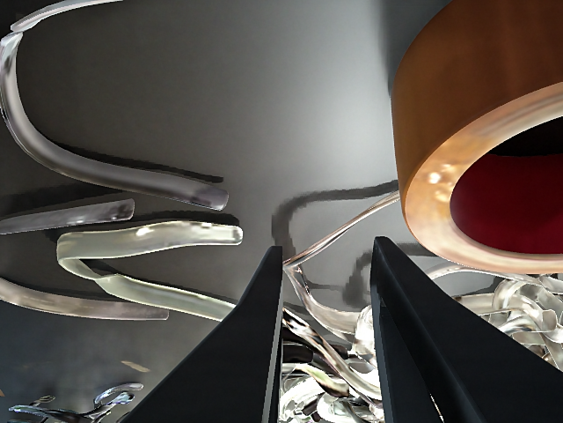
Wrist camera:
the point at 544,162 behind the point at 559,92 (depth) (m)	0.085
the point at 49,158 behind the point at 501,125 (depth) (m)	0.073
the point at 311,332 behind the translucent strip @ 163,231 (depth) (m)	0.082
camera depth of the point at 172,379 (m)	0.089
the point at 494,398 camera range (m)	0.080
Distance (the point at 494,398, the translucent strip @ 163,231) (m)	0.204
